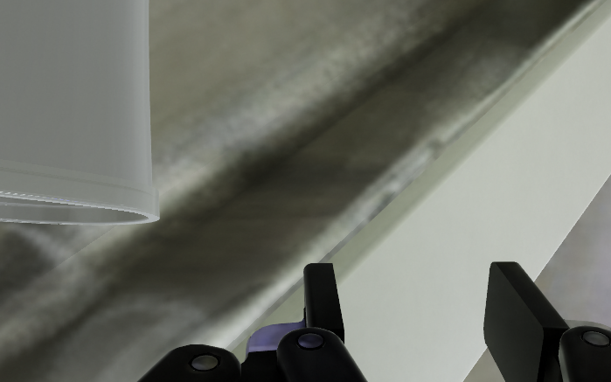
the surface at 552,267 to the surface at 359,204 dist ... 502 mm
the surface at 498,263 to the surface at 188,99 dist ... 251 mm
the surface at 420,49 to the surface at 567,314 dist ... 389 mm
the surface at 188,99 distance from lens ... 380 mm
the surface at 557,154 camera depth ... 403 mm
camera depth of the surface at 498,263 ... 164 mm
